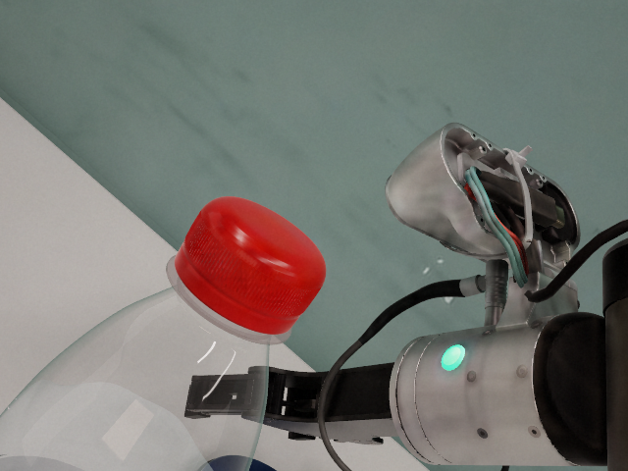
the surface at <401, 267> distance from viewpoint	61.1 cm
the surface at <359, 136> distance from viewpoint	61.5 cm
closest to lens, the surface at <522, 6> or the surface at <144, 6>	the surface at <522, 6>
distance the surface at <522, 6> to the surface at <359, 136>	16.0 cm
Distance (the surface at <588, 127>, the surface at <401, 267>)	17.9 cm
